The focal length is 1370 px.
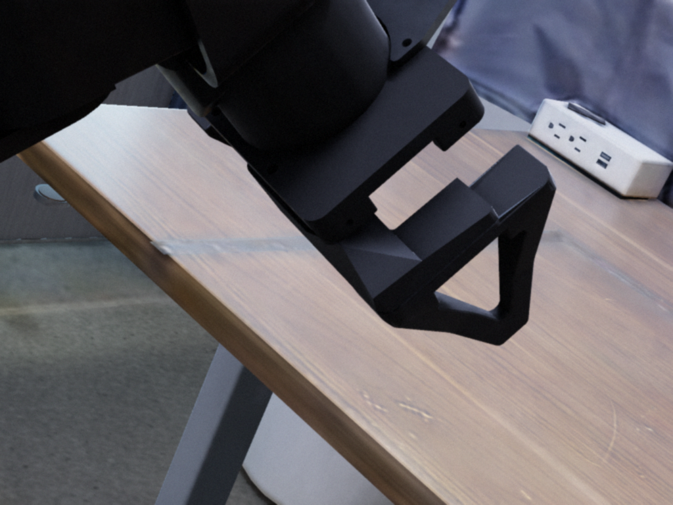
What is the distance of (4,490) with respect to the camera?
2048 millimetres

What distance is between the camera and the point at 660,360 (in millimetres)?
1045

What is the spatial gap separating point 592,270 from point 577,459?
356 millimetres

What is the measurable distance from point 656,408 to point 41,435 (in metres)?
1.444

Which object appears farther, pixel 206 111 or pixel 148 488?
pixel 148 488

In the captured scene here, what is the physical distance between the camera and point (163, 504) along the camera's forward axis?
4.711ft

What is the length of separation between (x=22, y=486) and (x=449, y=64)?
1781 mm

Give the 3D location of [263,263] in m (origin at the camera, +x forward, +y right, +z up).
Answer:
(0.924, -0.049, -0.007)

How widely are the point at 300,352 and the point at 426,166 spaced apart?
1.518ft

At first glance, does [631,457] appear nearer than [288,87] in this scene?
No

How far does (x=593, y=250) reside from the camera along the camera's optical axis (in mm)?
1222

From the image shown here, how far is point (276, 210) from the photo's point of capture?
101.8cm

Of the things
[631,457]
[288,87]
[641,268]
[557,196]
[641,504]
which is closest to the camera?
[288,87]

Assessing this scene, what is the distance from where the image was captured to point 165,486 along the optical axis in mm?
1434

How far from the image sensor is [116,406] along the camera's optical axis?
237.0cm

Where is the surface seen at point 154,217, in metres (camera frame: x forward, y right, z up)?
(0.922, -0.123, 0.023)

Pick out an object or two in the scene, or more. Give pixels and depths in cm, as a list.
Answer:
- white box [626, 166]: 140.2 cm

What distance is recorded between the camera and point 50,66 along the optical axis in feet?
1.172
